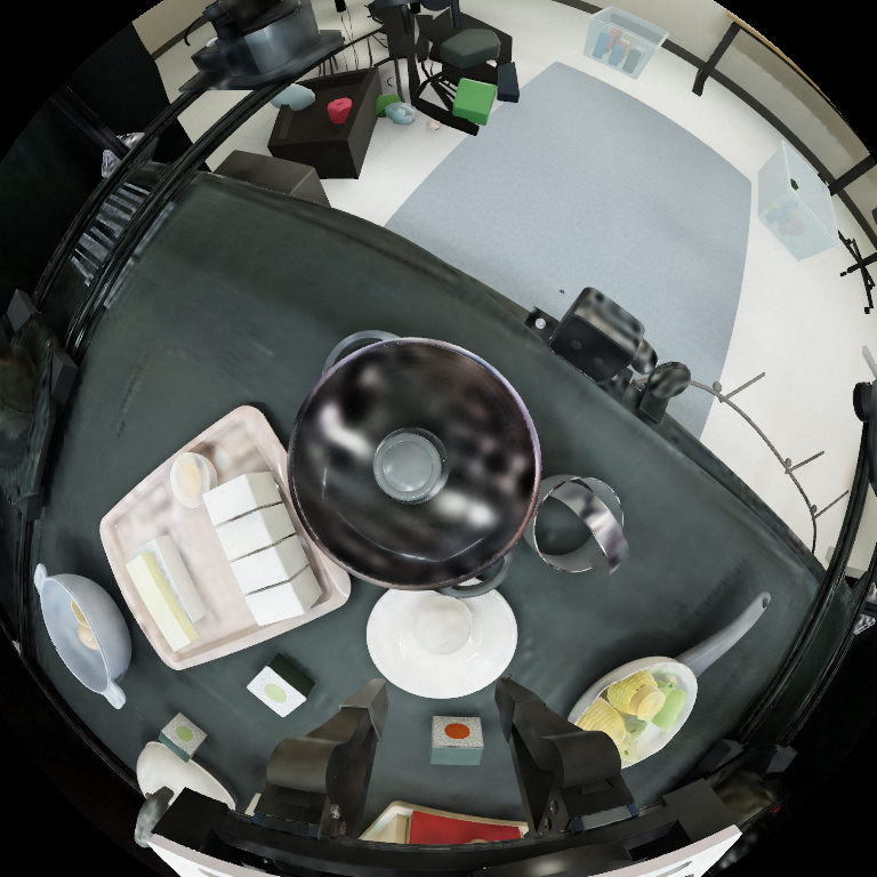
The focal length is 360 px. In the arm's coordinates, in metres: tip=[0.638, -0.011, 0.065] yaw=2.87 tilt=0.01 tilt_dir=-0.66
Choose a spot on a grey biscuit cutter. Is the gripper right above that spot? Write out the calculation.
Grey biscuit cutter: at (612, 540)
Spot straight below the gripper: (441, 641)
Error right in the image ≈ 0.079 m
Error up in the image ≈ 0.069 m
Image right, in the arm's axes = (cos(yaw), sin(yaw)) = (cos(2.87), sin(2.87)) = (-0.963, 0.268)
Image up, in the arm's axes = (-sin(yaw), cos(yaw)) = (-0.268, -0.963)
Move = error right × image right + error up × image up = 0.079 × (-0.963, 0.268) + 0.069 × (-0.268, -0.963) = (-0.095, -0.045) m
Target = tip + move = (0.638, -0.011) + (-0.095, -0.045) = (0.543, -0.056) m
Distance to move = √((-0.095)² + (-0.045)²) = 0.105 m
Lined up (within 0.02 m)? 0.105 ≥ 0.02, so no
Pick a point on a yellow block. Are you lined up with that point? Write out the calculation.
Yellow block: at (175, 626)
Spot straight below the gripper: (441, 641)
Error right in the image ≈ -0.192 m
Error up in the image ≈ -0.017 m (measured in the arm's xy plane; from this camera angle, the point appears above the landing spot)
Image right, in the arm's axes = (cos(yaw), sin(yaw)) = (cos(2.87), sin(2.87)) = (-0.963, 0.268)
Image up, in the arm's axes = (-sin(yaw), cos(yaw)) = (-0.268, -0.963)
Move = error right × image right + error up × image up = -0.192 × (-0.963, 0.268) + (-0.017) × (-0.268, -0.963) = (0.189, -0.035) m
Target = tip + move = (0.638, -0.011) + (0.189, -0.035) = (0.827, -0.046) m
Distance to move = √(0.189² + (-0.035)²) = 0.192 m
Lined up (within 0.02 m)? 0.192 ≥ 0.02, so no
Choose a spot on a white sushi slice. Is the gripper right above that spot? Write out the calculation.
White sushi slice: at (240, 534)
Spot straight below the gripper: (441, 641)
Error right in the image ≈ -0.119 m
Error up in the image ≈ 0.061 m
Image right, in the arm's axes = (cos(yaw), sin(yaw)) = (cos(2.87), sin(2.87)) = (-0.963, 0.268)
Image up, in the arm's axes = (-sin(yaw), cos(yaw)) = (-0.268, -0.963)
Move = error right × image right + error up × image up = -0.119 × (-0.963, 0.268) + 0.061 × (-0.268, -0.963) = (0.098, -0.091) m
Target = tip + move = (0.638, -0.011) + (0.098, -0.091) = (0.736, -0.102) m
Distance to move = √(0.098² + (-0.091)²) = 0.134 m
Lined up (within 0.02 m)? 0.134 ≥ 0.02, so no
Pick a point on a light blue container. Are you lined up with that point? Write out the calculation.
Light blue container: at (95, 600)
Spot straight below the gripper: (441, 641)
Error right in the image ≈ -0.303 m
Error up in the image ≈ -0.023 m (measured in the arm's xy plane; from this camera angle, the point appears above the landing spot)
Image right, in the arm's axes = (cos(yaw), sin(yaw)) = (cos(2.87), sin(2.87)) = (-0.963, 0.268)
Image up, in the arm's axes = (-sin(yaw), cos(yaw)) = (-0.268, -0.963)
Move = error right × image right + error up × image up = -0.303 × (-0.963, 0.268) + (-0.023) × (-0.268, -0.963) = (0.298, -0.059) m
Target = tip + move = (0.638, -0.011) + (0.298, -0.059) = (0.936, -0.070) m
Distance to move = √(0.298² + (-0.059)²) = 0.304 m
Lined up (within 0.02 m)? 0.304 ≥ 0.02, so no
